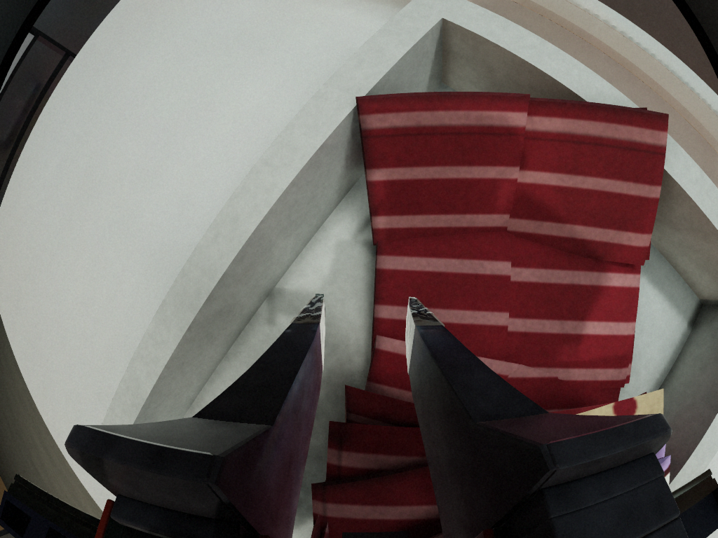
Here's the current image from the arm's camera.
Determine the displacement, expressed in the gripper frame, that brings the fingertips to point (388, 314). Measure in millimetres. Right by 13 millimetres; down by 42 millimetres; forward by 50 millimetres
point (503, 288) less than 45 millimetres from the end effector fingertips
Answer yes or no. No
Compute the distance along the gripper's forward axis from the finger tips to point (214, 189). Measure in millimetres. 134 millimetres
By how much, and which way, is point (214, 189) off to the side of the gripper? Measure in millimetres. Left by 108 millimetres
